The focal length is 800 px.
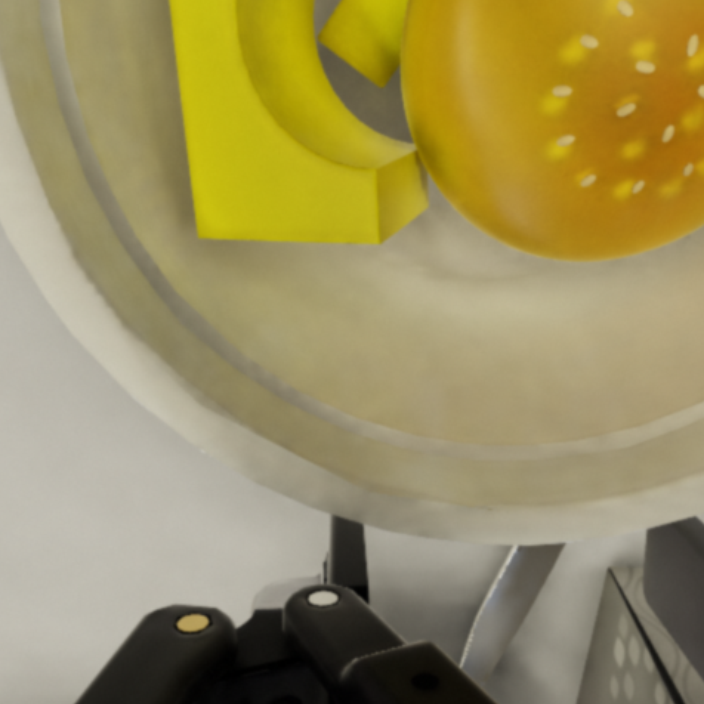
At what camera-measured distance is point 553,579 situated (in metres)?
0.198

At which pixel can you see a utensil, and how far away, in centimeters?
(512,576), 19.2 centimeters

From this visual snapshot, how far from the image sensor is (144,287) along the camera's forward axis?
118 millimetres

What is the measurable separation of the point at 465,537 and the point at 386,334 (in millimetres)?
42

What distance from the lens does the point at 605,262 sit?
159mm

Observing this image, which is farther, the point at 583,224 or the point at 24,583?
the point at 24,583

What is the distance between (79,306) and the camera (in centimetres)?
11.1

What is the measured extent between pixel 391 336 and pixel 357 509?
3.8 centimetres

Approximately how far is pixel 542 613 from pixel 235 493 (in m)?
0.083

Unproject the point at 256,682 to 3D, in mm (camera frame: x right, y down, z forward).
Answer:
(-13, 46, 110)

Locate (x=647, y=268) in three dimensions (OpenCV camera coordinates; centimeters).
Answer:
(5.7, -1.6, 15.3)

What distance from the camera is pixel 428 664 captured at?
0.094 metres

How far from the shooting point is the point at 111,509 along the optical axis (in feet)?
0.628

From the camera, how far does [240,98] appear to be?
114 millimetres

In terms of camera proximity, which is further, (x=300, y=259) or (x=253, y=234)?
(x=300, y=259)

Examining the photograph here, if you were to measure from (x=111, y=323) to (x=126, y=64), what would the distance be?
0.138ft

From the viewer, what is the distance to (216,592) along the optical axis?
0.200 metres
